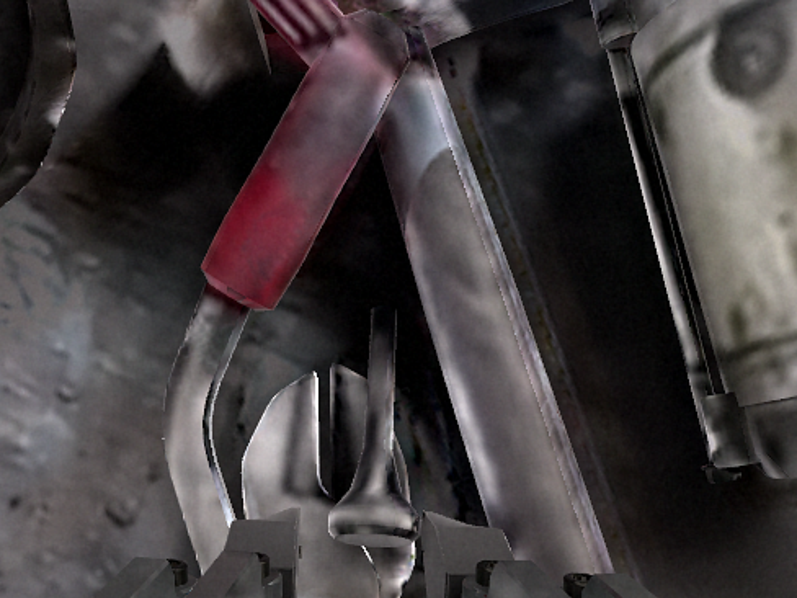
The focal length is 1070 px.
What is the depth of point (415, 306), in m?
0.28
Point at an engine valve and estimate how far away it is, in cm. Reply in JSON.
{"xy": [361, 508], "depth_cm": 23.5}
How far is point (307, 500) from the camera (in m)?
0.26
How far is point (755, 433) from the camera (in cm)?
23.1
